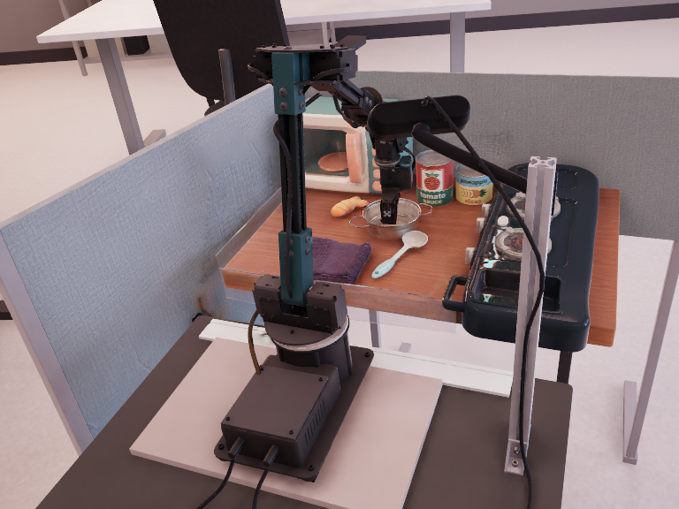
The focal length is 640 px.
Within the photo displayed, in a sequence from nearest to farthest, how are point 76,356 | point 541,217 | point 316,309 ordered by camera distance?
point 541,217 → point 316,309 → point 76,356

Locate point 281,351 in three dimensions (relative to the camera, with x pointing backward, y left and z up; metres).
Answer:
(-0.739, 0.067, -0.112)

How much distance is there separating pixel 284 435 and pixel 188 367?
0.26 meters

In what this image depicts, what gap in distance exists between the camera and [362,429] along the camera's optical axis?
0.73m

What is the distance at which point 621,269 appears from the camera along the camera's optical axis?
2127mm

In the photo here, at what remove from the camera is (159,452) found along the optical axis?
0.73 metres

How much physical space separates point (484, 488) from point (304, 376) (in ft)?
0.73

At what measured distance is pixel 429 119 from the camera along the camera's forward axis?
1.843 ft

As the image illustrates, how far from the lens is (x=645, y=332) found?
186.2 centimetres

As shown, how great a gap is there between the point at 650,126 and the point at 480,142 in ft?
0.93

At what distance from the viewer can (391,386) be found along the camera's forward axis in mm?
781

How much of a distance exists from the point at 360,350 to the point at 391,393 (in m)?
0.07

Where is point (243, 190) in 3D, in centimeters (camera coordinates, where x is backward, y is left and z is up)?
(-119.3, 17.9, 12.0)

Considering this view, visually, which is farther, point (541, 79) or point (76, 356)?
point (541, 79)

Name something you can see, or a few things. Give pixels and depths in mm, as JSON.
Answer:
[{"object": "white spoon", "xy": [409, 242], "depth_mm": 1048}, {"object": "metal pot", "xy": [407, 216], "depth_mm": 1121}]

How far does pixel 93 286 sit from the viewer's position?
3.139ft

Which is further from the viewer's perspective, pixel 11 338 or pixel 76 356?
pixel 11 338

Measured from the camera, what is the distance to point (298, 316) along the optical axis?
2.399 ft
